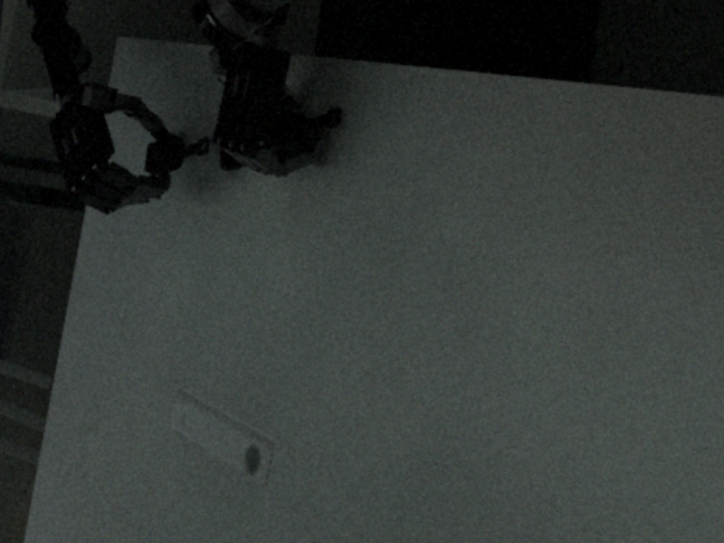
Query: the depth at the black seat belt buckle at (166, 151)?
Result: 1.99 meters.
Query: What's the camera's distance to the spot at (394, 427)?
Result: 1.62 meters.
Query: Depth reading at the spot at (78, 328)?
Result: 2.37 meters.
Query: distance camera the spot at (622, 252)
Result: 1.36 meters.
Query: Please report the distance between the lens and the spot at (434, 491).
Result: 1.55 meters.
